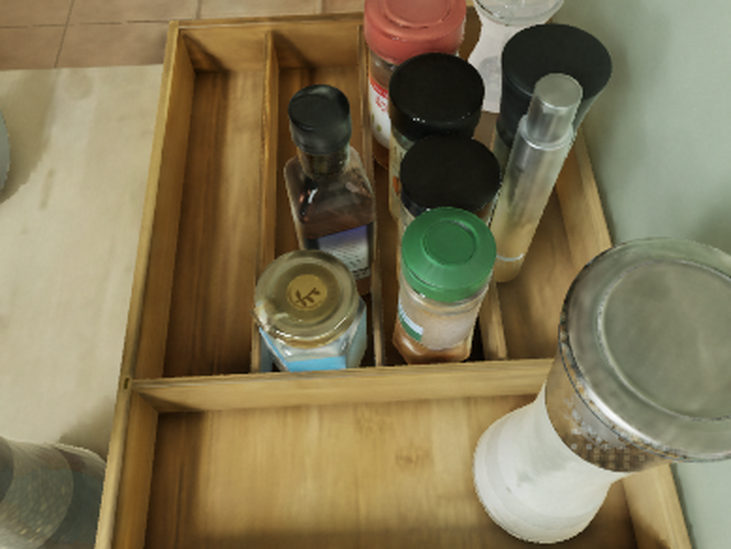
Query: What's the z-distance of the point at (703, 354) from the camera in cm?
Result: About 17 centimetres
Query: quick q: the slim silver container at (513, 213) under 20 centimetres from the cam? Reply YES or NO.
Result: NO
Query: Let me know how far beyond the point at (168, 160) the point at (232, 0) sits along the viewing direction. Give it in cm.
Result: About 148 centimetres
